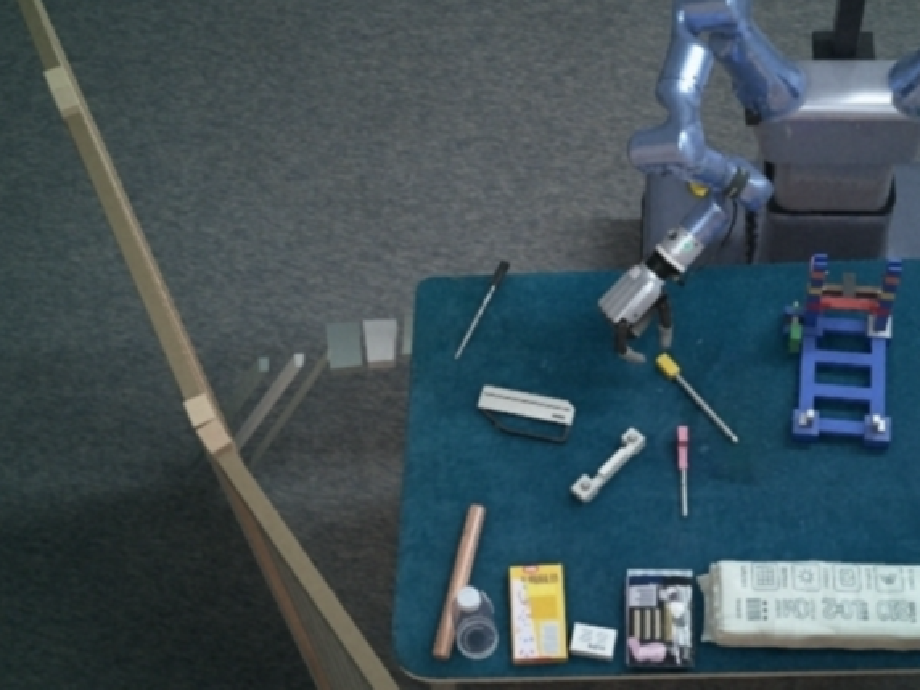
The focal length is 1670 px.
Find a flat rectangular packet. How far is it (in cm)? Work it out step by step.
Location: (655, 597)
Opposite edges: (625, 618), (692, 618)
Apparent span = 692 - 625 = 67 px
Physical span ≈ 10.0 cm
Depth = focal length × physical span / apparent span = 1670 × 10.0 / 67 = 249.3 cm
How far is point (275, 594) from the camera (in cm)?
181.7
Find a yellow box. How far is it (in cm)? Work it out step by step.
Location: (536, 631)
Opposite edges: (535, 566), (540, 662)
Apparent span = √((540 - 535)² + (662 - 566)²) = 96 px
Physical span ≈ 15.2 cm
Depth = focal length × physical span / apparent span = 1670 × 15.2 / 96 = 264.4 cm
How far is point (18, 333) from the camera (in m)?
3.742
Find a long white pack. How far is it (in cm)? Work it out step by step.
Location: (875, 615)
Opposite edges: (820, 648), (822, 561)
Apparent span = √((822 - 820)² + (648 - 561)²) = 87 px
Physical span ≈ 12.7 cm
Depth = focal length × physical span / apparent span = 1670 × 12.7 / 87 = 243.8 cm
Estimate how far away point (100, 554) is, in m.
3.438
